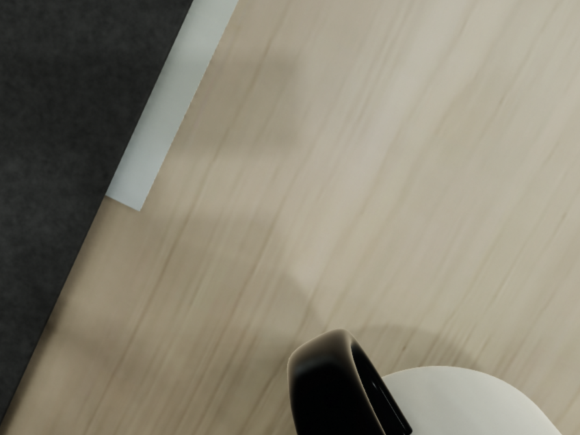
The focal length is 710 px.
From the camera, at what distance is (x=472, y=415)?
0.17 m

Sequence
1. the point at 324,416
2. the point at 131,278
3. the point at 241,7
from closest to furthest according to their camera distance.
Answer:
1. the point at 324,416
2. the point at 241,7
3. the point at 131,278

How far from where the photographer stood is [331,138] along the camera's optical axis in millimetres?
226

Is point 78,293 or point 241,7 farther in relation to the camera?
point 78,293

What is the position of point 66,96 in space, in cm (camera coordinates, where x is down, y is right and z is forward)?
(-3.8, -7.0, 21.9)

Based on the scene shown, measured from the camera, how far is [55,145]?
22.3 cm

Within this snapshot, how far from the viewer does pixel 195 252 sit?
9.26 inches

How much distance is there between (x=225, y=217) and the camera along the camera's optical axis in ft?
0.76

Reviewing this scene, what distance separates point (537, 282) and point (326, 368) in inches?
5.04

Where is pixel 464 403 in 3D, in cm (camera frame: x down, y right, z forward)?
(4.5, 4.3, 17.3)

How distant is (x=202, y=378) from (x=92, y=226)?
65 millimetres

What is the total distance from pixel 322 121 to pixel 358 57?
0.02 metres

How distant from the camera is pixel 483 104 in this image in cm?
22.3

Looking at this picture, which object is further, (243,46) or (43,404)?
(43,404)

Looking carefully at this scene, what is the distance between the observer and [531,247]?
23.3 centimetres

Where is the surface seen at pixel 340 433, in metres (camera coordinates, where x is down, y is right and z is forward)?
(0.037, 0.009, 0.120)

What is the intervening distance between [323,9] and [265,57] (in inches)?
0.89

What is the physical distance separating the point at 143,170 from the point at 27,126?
0.125 ft

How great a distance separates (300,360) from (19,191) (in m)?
0.13

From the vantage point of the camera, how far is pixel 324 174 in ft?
0.75

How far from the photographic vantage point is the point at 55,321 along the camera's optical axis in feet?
0.79

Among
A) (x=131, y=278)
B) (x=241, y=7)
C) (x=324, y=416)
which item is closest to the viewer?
(x=324, y=416)

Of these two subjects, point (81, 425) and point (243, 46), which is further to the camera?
point (81, 425)
